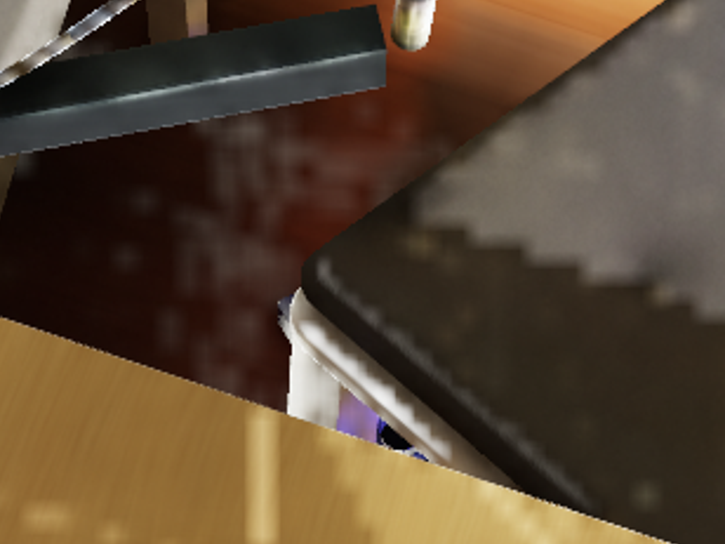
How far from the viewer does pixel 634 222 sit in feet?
6.672

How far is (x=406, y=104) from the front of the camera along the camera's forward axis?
2.630m

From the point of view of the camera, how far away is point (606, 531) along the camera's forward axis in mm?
1697

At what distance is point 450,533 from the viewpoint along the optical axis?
1.694 meters

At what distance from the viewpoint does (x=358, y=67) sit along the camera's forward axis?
1.217 m

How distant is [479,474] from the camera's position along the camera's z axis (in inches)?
79.55

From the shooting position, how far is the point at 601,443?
6.498ft
